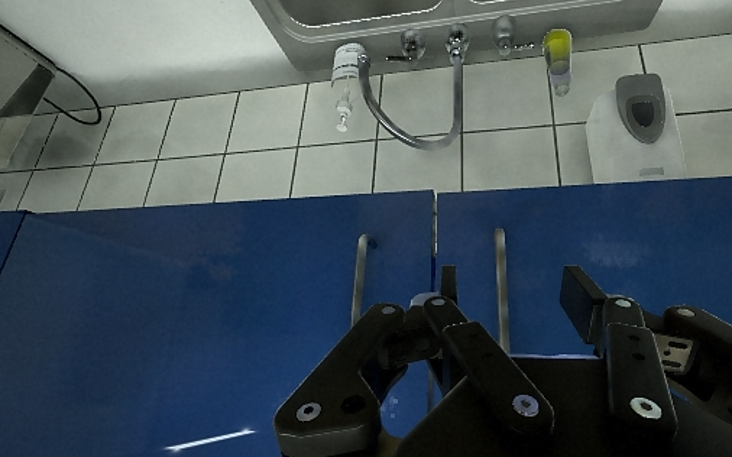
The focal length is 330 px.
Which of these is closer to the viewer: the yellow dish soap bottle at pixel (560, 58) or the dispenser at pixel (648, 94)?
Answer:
the dispenser
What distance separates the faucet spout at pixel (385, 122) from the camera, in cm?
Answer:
59.9 cm
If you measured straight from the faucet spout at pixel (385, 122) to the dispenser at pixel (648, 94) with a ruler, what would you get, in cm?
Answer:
47.0 cm
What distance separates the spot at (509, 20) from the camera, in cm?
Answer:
70.1 cm
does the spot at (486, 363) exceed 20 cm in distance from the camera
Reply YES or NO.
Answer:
NO
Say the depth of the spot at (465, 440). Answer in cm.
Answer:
6.2 cm
